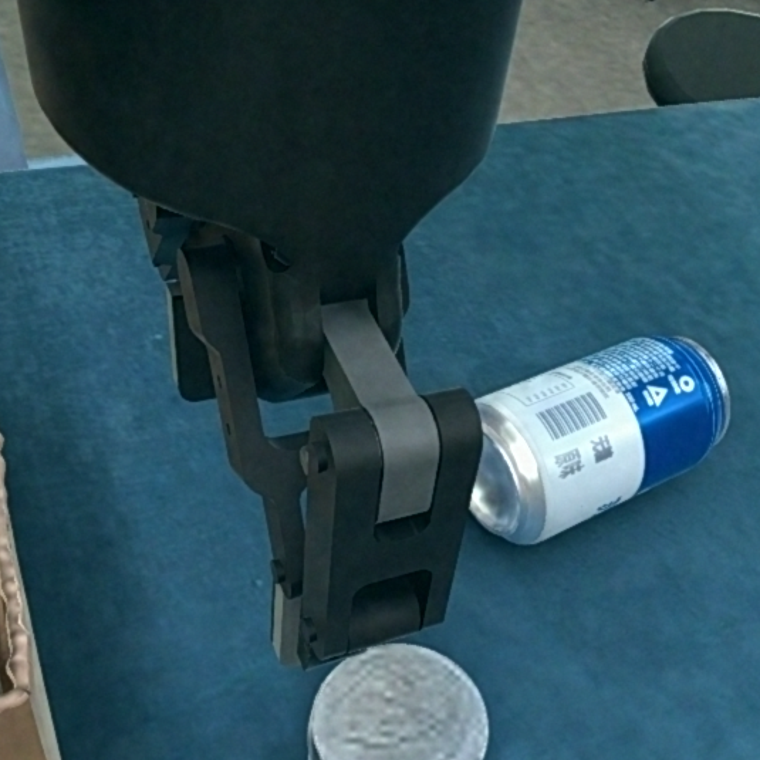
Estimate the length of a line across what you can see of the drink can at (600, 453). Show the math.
Physical span ≈ 6.2 cm
Edge pixels: (566, 365), (619, 502)
Span in the image = √((619 - 566)² + (502 - 365)²) = 147 px
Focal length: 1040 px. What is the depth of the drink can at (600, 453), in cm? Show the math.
Depth = focal length · physical span / span in the image = 1040 · 6.2 / 147 = 43.9 cm
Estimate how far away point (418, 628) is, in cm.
19.8
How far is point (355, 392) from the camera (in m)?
0.160
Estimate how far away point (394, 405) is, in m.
0.158
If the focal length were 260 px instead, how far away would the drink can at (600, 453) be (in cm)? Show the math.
Depth = focal length · physical span / span in the image = 260 · 6.2 / 147 = 11.0 cm
